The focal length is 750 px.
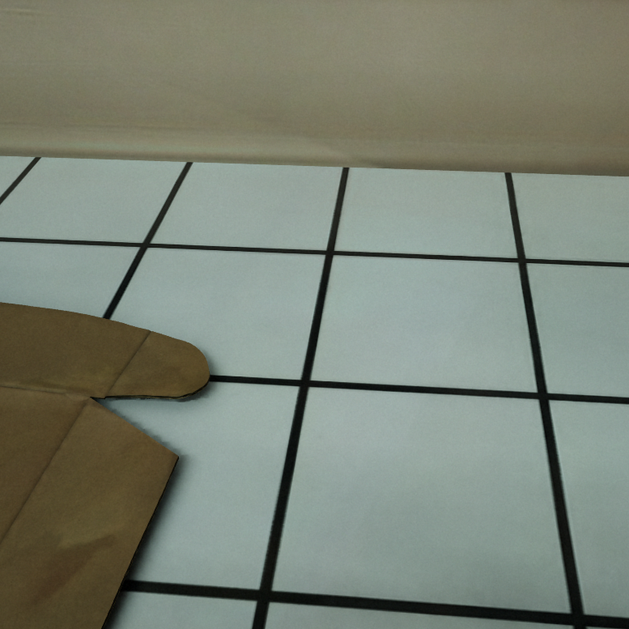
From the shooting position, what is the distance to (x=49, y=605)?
0.237 metres

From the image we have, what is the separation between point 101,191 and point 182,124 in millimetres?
91

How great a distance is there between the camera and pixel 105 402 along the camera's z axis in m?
0.316

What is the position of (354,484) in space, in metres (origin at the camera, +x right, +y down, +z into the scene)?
(0.015, 0.063, 0.277)

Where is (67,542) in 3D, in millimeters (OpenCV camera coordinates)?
(-83, 77, 255)

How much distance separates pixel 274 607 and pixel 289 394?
0.319ft

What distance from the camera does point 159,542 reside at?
0.261m

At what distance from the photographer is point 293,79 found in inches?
19.32

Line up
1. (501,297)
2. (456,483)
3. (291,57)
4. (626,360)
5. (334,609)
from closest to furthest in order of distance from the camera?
(334,609) < (456,483) < (626,360) < (501,297) < (291,57)

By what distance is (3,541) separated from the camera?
0.849ft

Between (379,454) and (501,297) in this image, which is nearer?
(379,454)

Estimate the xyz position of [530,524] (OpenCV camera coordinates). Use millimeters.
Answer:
(76, 74, 259)

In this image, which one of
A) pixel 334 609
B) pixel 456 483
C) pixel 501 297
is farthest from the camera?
pixel 501 297

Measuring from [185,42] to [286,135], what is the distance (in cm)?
8.6

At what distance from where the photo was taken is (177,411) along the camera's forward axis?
0.310 metres

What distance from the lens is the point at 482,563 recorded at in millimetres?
248

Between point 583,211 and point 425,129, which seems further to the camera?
point 425,129

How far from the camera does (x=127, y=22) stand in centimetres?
48.2

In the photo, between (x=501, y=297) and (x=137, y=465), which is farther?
(x=501, y=297)

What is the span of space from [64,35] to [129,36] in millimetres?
43

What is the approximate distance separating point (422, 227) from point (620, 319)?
4.69 inches

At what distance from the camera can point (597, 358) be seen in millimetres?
325

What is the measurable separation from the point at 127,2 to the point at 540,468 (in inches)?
14.79
